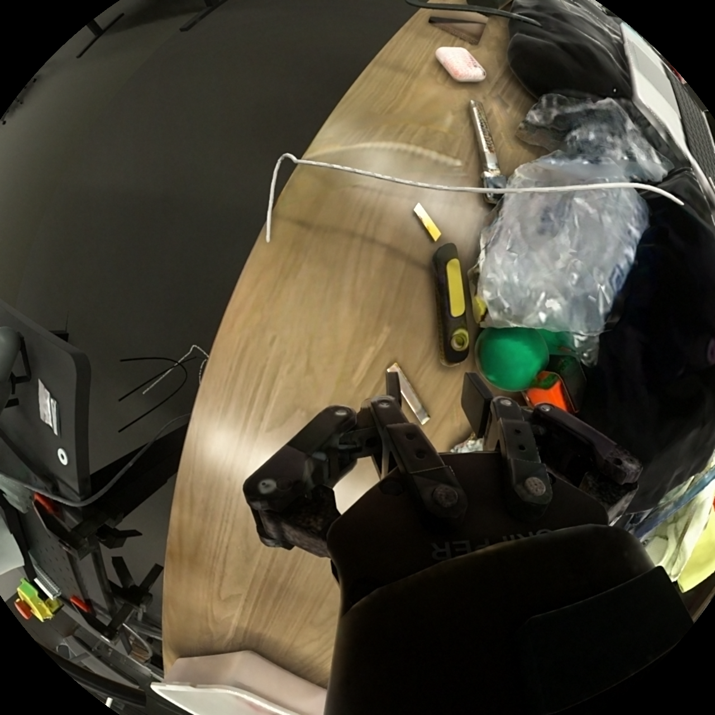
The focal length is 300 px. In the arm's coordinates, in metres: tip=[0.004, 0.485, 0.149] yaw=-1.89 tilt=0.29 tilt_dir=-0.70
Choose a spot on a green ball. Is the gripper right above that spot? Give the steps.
Green ball: at (501, 358)
Spot straight below the gripper: (406, 371)
Error right in the image ≈ 0.072 m
Error up in the image ≈ 0.013 m
Image right, in the arm's axes = (cos(yaw), sin(yaw)) = (cos(-1.89), sin(-1.89)) = (-0.314, -0.949)
Image up, in the arm's axes = (-sin(yaw), cos(yaw)) = (0.949, -0.314)
Move = error right · image right + error up · image up = 0.072 · (-0.314, -0.949) + 0.013 · (0.949, -0.314) = (-0.010, -0.072) m
Target = tip + move = (0.004, 0.485) + (-0.010, -0.072) = (-0.006, 0.413) m
Distance to move = √((-0.010)² + (-0.072)²) = 0.073 m
Lined up (within 0.02 m)? 0.073 ≥ 0.02, so no
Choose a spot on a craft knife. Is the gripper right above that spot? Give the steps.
Craft knife: at (452, 300)
Spot straight below the gripper: (406, 371)
Error right in the image ≈ 0.036 m
Error up in the image ≈ 0.059 m
Image right, in the arm's axes = (cos(yaw), sin(yaw)) = (cos(-1.89), sin(-1.89)) = (-0.314, -0.949)
Image up, in the arm's axes = (-sin(yaw), cos(yaw)) = (0.949, -0.314)
Move = error right · image right + error up · image up = 0.036 · (-0.314, -0.949) + 0.059 · (0.949, -0.314) = (0.045, -0.053) m
Target = tip + move = (0.004, 0.485) + (0.045, -0.053) = (0.049, 0.432) m
Distance to move = √(0.045² + (-0.053)²) = 0.070 m
Lined up (within 0.02 m)? 0.070 ≥ 0.02, so no
